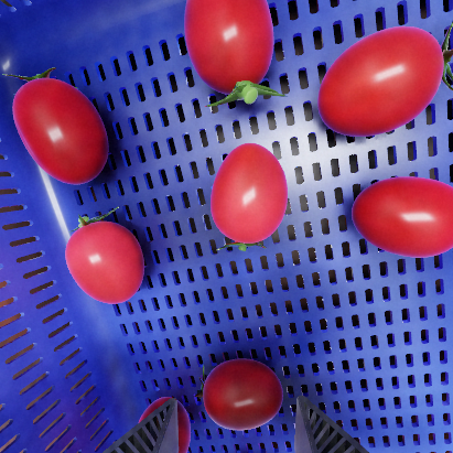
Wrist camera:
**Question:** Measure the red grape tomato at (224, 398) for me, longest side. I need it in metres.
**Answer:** 0.040 metres.

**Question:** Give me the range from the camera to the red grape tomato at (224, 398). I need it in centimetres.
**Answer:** 11.2 centimetres.

